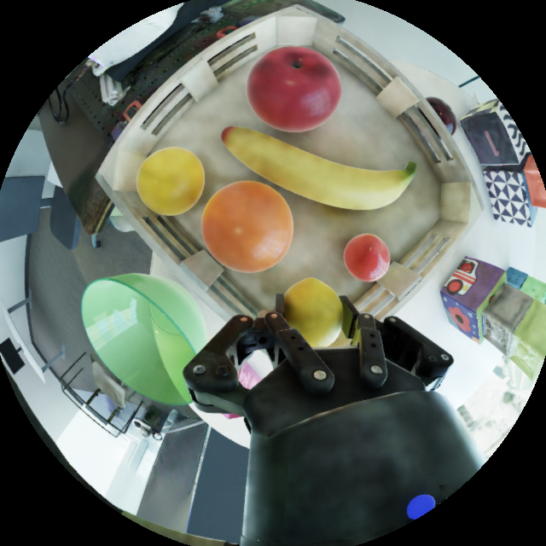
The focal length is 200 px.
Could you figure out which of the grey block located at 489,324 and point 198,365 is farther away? The grey block located at 489,324.
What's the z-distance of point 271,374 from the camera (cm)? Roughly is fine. 8 cm.
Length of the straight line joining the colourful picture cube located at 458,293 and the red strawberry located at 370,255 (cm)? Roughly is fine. 16 cm.
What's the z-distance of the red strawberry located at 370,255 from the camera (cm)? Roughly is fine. 14 cm.
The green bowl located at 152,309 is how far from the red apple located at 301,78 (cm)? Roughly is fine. 28 cm.
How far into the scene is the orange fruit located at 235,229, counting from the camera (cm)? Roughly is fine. 11 cm.
